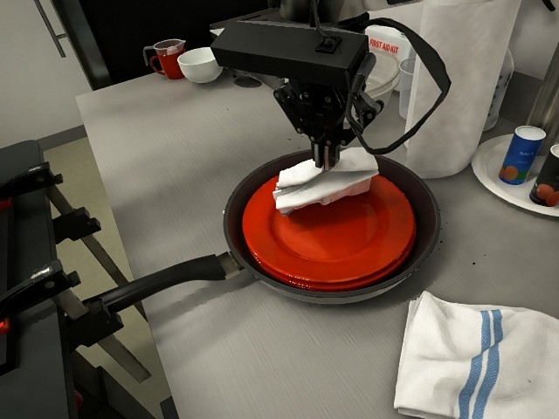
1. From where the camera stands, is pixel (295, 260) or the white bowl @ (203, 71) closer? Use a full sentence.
Pixel (295, 260) and the white bowl @ (203, 71) differ in depth, and the closer of them is pixel (295, 260).
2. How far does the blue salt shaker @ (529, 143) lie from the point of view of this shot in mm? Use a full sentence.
The blue salt shaker @ (529, 143) has a depth from the camera of 551 mm.
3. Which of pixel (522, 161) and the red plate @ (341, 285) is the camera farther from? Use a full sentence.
Of pixel (522, 161) and the red plate @ (341, 285), the camera is farther from pixel (522, 161).
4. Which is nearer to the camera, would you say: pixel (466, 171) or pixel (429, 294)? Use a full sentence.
Of the two, pixel (466, 171) and pixel (429, 294), the one nearest the camera is pixel (429, 294).
